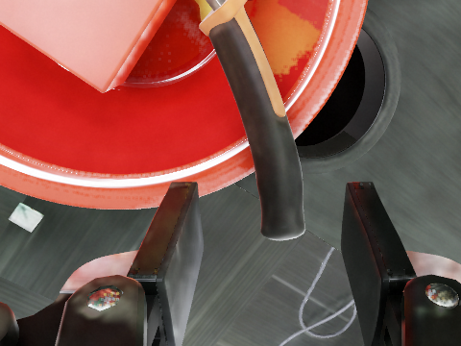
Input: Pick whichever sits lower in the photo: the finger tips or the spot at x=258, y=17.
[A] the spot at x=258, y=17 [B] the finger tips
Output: [B] the finger tips
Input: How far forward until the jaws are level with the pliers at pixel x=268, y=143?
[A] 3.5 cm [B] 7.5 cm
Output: [A] 3.5 cm
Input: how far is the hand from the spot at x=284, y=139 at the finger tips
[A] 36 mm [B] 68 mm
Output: [A] 36 mm
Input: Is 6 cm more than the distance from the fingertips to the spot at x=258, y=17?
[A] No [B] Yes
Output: [A] No
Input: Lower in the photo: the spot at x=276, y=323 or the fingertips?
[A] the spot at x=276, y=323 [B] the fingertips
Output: [A] the spot at x=276, y=323
